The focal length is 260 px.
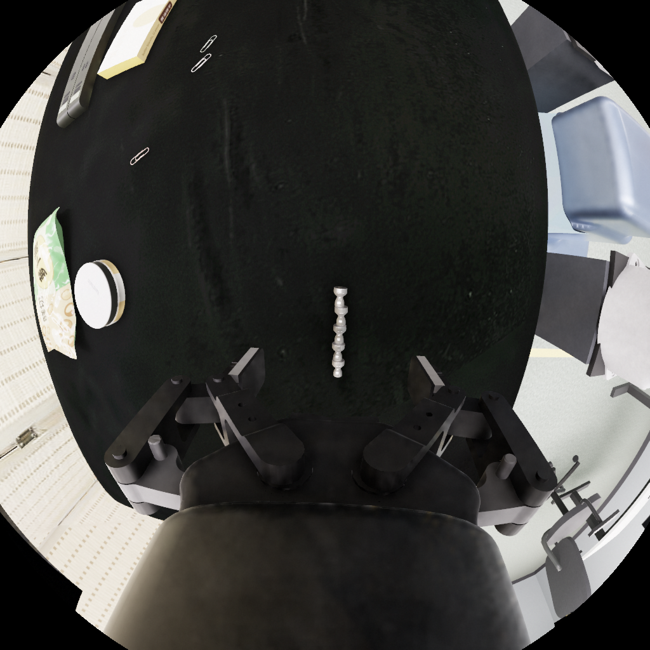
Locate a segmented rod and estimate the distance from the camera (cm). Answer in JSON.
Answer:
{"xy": [336, 344], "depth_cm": 21.8}

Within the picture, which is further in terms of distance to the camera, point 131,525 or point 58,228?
point 131,525

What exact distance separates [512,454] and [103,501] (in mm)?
1071

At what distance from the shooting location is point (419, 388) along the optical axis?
0.12 metres

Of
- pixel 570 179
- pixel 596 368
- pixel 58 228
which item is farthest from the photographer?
pixel 570 179

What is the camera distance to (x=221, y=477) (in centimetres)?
5.7

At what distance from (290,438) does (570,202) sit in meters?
0.52

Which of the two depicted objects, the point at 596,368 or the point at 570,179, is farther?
the point at 570,179

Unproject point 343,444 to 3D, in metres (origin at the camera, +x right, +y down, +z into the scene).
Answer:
(0.006, 0.036, 0.073)

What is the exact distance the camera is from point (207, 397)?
10.0 centimetres

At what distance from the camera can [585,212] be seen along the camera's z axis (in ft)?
0.79

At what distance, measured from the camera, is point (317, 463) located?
6.5cm

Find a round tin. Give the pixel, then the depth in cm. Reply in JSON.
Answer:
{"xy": [110, 265], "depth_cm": 21.0}

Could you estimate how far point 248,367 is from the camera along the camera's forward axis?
122 millimetres

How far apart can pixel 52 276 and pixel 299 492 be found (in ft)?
1.26

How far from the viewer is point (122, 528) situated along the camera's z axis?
48.3cm

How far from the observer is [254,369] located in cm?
13.1

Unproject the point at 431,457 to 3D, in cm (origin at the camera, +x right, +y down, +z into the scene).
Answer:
(3.2, 3.9, 6.6)

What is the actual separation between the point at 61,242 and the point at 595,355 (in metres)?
0.71
